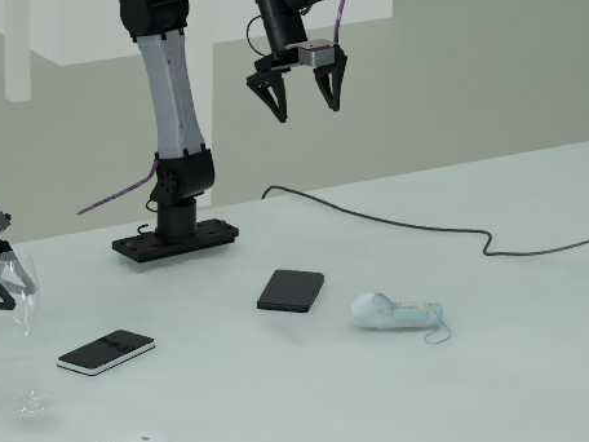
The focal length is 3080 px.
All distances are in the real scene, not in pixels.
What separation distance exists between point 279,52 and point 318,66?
0.107 meters

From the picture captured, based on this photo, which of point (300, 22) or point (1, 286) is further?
point (300, 22)

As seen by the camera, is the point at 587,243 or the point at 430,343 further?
the point at 587,243

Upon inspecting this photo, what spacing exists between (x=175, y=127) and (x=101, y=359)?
495 mm

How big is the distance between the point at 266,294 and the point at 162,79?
37.4 cm

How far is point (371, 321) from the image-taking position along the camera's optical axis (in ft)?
14.989

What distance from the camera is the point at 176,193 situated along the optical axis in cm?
477.4

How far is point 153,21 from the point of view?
471.7 centimetres

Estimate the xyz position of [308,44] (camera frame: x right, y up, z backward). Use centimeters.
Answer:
(2.0, 25.8, -450.4)

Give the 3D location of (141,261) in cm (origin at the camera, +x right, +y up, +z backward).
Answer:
(-23.8, -6.3, -477.9)

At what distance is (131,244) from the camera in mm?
4790

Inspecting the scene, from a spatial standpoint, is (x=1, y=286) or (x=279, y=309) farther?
(x=279, y=309)

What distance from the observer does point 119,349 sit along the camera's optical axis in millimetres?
4450

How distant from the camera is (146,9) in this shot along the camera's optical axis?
4.704m

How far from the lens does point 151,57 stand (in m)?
4.748

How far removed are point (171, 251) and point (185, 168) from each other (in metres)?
0.139

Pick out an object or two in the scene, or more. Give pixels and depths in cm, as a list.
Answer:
- black phone [102,358]: 441.6 cm
- clear stemmed glass [18,265]: 411.9 cm

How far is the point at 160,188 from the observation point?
478.3 cm
